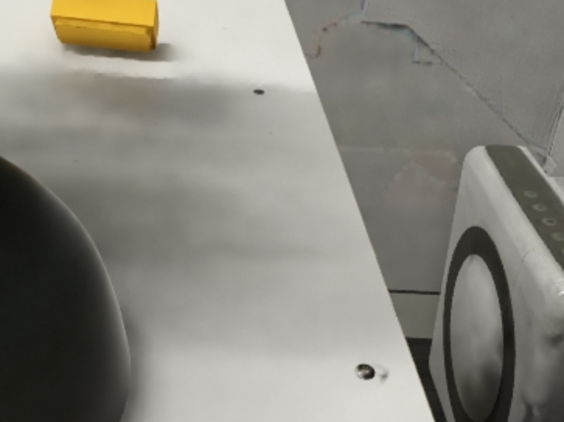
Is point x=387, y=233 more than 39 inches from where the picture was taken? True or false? True.
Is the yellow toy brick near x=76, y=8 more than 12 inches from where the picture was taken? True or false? True.
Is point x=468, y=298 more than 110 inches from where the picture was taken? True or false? False.
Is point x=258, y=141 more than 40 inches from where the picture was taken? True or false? False.
